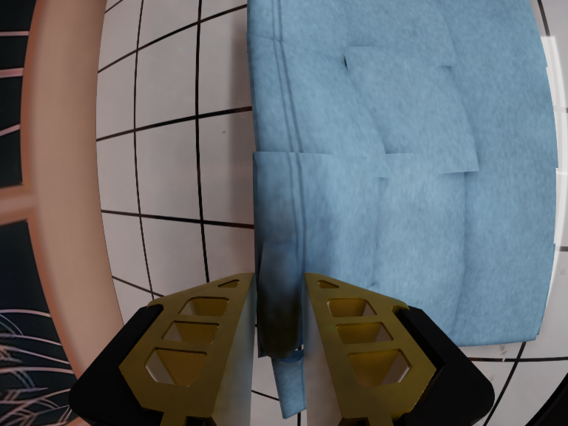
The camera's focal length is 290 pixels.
Which is further into the scene, the spot at (163, 292) or the spot at (310, 282)? Use a full sentence.
Checking the spot at (163, 292) against the spot at (310, 282), the farther from the camera turns out to be the spot at (163, 292).
Which is further into the scene, the spot at (248, 303) or the spot at (35, 106)? Use a full sentence.
Checking the spot at (248, 303) against the spot at (35, 106), the farther from the camera turns out to be the spot at (35, 106).
Which is further into the scene, the spot at (322, 15) or the spot at (232, 332)? Use a full sentence.
Checking the spot at (322, 15) against the spot at (232, 332), the farther from the camera turns out to be the spot at (322, 15).
How far does the spot at (547, 145) lie from the point of view of this shot? Use a full sentence.
The depth of the spot at (547, 145) is 0.129 m.
